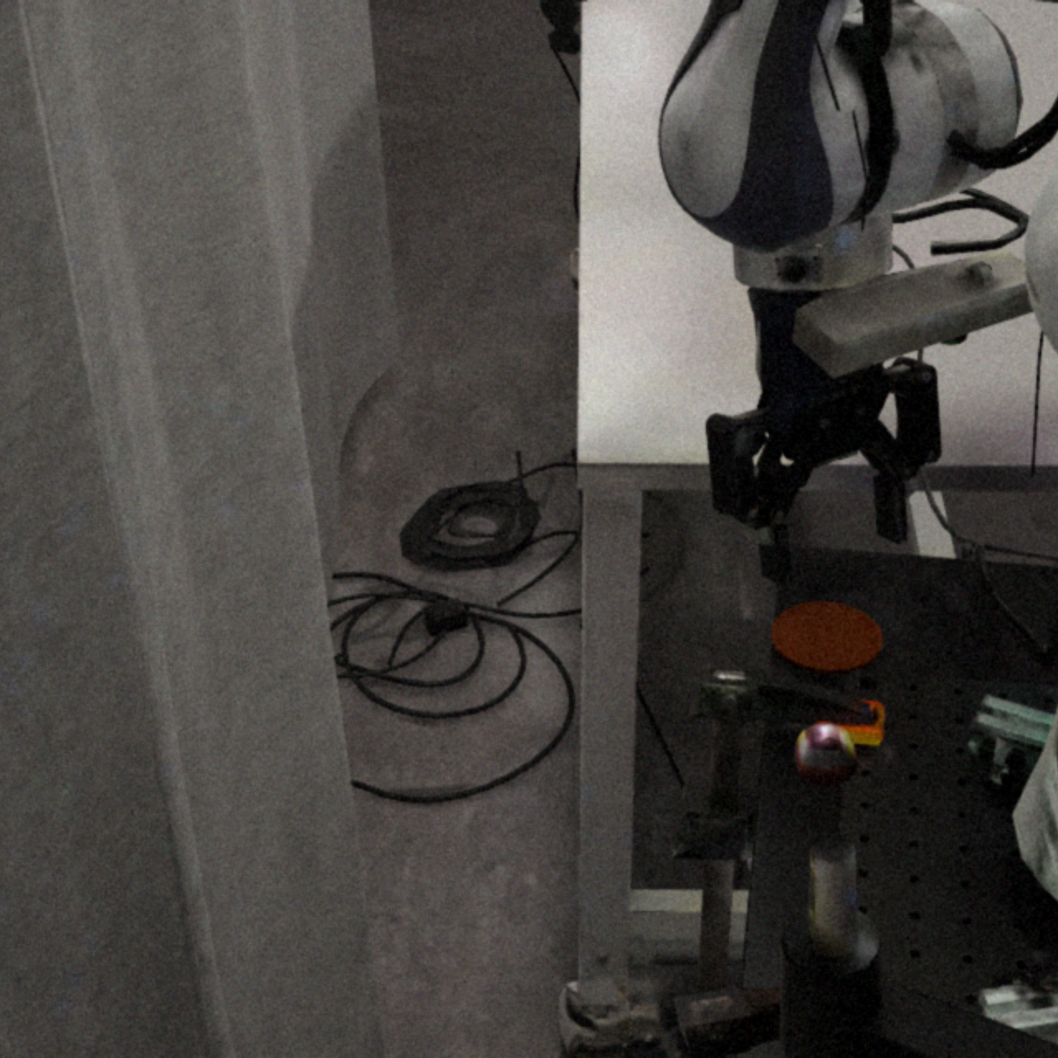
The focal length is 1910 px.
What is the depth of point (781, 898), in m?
0.97
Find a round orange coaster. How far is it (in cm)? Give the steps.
Location: (820, 635)
Opposite edges: (770, 638), (882, 638)
Apparent size = 882 - 770 = 112 px
Actual size ≈ 6.7 cm
Distance = focal length × actual size / apparent size = 1910 × 6.7 / 112 = 114.3 cm
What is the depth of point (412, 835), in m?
2.20
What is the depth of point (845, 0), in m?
0.82
